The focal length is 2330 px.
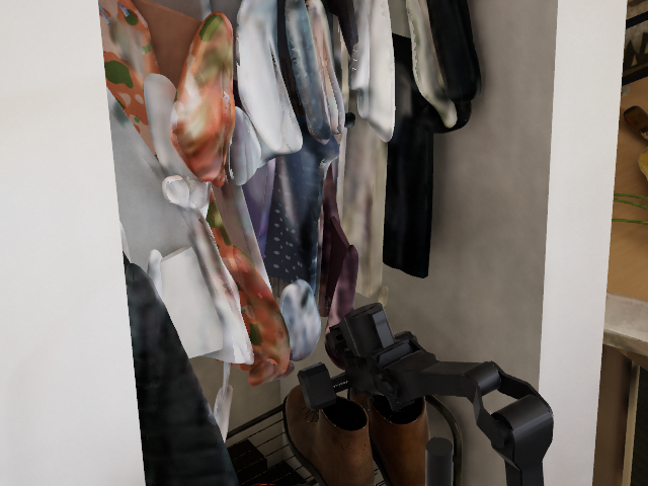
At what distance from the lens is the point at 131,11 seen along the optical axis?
3115 millimetres

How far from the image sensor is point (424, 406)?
3737 millimetres

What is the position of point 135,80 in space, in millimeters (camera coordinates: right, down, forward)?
(-259, -223, 3192)

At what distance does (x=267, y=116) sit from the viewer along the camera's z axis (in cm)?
321.5

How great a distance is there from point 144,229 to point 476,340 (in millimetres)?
702

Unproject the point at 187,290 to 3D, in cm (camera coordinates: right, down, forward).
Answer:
(-19.3, 6.7, 329.7)

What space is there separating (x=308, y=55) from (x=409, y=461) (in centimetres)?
82.4

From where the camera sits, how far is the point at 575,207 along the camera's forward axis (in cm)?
345.7

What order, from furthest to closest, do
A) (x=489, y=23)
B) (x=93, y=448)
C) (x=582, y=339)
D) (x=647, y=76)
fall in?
(x=647, y=76) > (x=582, y=339) > (x=489, y=23) > (x=93, y=448)

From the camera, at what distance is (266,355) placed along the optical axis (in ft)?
11.171

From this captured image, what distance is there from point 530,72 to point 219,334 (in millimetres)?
581

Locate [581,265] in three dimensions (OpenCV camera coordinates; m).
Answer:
(0.392, 0.035, 3.542)

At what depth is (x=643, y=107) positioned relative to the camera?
4.279 meters

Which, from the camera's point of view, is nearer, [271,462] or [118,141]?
[118,141]

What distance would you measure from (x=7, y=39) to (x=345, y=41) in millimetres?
768

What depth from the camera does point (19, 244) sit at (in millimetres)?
2828

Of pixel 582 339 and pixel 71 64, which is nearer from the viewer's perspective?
pixel 71 64

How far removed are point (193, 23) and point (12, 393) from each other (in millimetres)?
549

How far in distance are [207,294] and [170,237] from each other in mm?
103

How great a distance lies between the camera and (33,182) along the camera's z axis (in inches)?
109.92

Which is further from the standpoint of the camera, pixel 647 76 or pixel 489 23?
pixel 647 76

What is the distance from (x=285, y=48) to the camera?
3.240 m

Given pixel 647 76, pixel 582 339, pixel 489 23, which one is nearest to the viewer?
pixel 489 23
